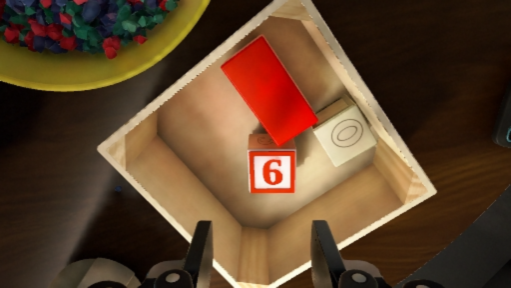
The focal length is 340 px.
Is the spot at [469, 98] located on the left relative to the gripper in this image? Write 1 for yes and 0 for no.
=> 0
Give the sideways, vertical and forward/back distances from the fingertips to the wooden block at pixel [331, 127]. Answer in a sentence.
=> Travel 4.2 cm to the right, 3.9 cm up and 5.9 cm forward.
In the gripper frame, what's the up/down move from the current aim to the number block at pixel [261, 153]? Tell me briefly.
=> Target offset 2.3 cm up.
